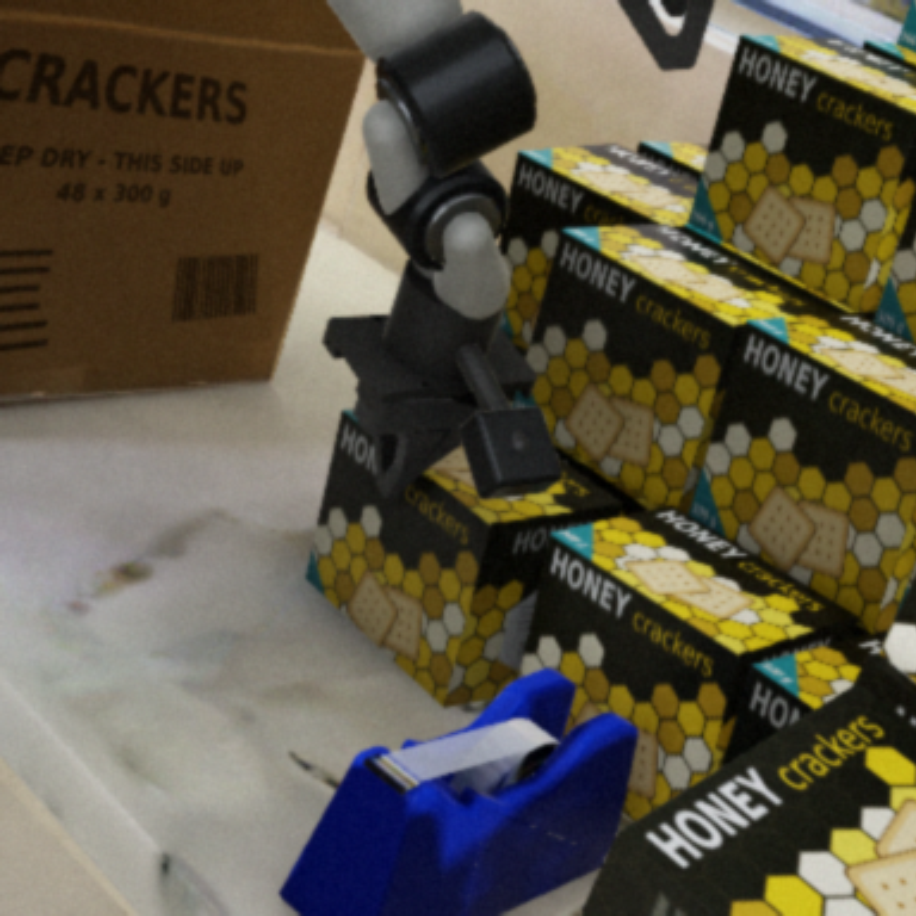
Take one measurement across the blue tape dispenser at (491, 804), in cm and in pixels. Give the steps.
Real size ≈ 19.3 cm
Opposite edges: (284, 901), (638, 737)
Size in the image = √((638 − 284)² + (901 − 737)²) = 390 px
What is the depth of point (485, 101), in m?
0.932
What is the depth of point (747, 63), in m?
1.220
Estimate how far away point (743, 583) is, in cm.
108.3
